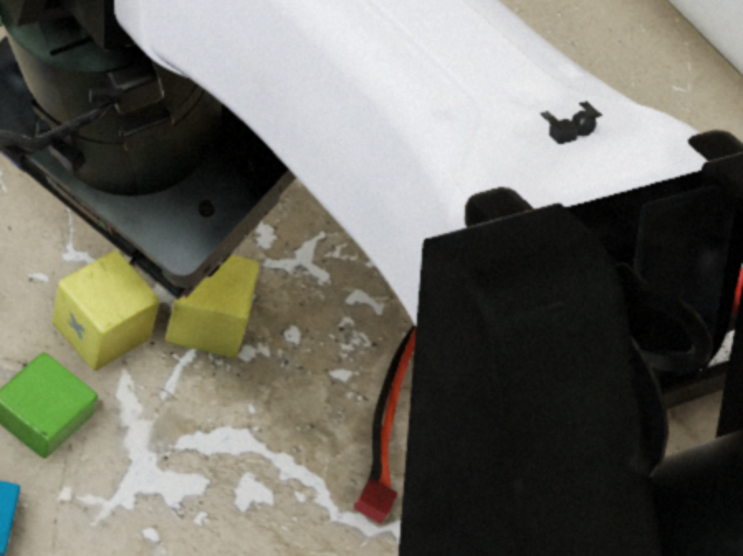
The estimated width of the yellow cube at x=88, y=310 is 1.6 inches.
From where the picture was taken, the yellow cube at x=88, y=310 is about 35.7 inches away.
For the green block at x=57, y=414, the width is 1.3 inches.
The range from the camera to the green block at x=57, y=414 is 35.2 inches.
